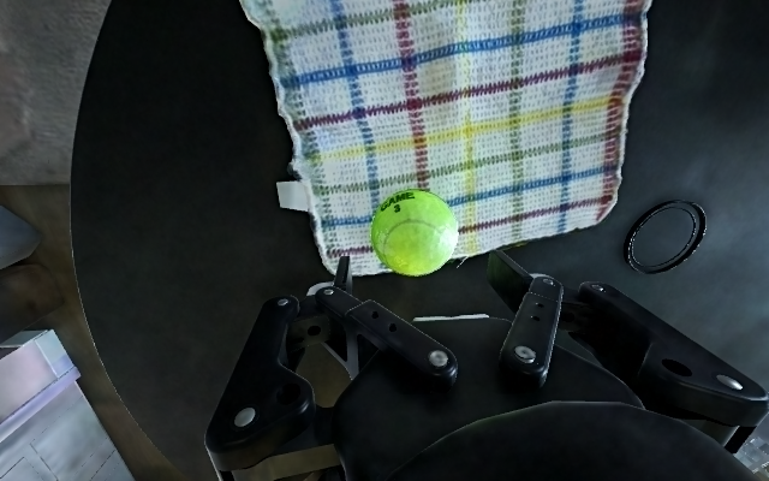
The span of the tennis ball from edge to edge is six centimetres.
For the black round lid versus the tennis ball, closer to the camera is the tennis ball.
